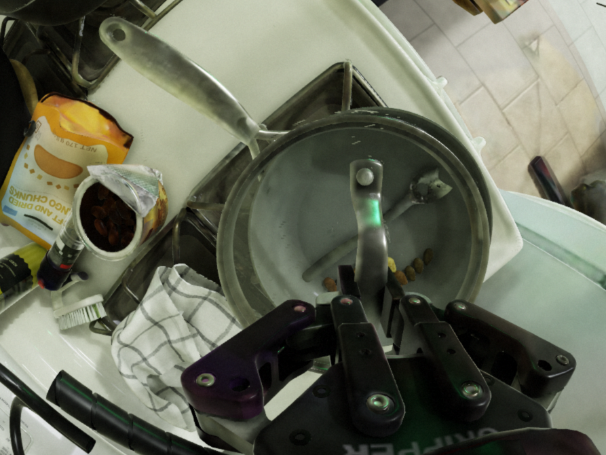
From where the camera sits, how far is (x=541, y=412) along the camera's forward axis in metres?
0.06

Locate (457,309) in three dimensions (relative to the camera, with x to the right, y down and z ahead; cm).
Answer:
(6.1, 3.1, 11.3)

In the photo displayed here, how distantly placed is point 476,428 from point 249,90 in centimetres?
31.4

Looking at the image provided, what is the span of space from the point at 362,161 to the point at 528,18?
1594mm

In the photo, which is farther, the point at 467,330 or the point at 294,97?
the point at 294,97

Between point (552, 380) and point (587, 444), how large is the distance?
5.3 centimetres

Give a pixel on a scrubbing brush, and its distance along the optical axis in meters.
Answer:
[87,307], 0.318 meters

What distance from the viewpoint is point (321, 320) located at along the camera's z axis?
4.56 inches

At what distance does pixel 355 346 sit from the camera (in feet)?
0.28

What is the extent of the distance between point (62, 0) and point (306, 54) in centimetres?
23.8

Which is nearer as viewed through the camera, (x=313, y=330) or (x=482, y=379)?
(x=482, y=379)

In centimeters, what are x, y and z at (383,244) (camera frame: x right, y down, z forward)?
(3.6, 0.7, 14.1)

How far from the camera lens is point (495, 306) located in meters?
0.33

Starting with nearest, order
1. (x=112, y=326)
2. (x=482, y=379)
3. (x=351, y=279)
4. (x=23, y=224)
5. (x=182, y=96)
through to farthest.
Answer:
1. (x=482, y=379)
2. (x=351, y=279)
3. (x=182, y=96)
4. (x=23, y=224)
5. (x=112, y=326)

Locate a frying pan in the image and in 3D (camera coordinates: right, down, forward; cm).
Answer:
(179,76), at (-8.2, -10.3, 18.9)

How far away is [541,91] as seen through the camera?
108.4 cm

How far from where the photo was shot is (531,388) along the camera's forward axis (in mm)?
73

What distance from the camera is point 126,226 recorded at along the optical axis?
0.31m

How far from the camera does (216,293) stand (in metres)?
0.30
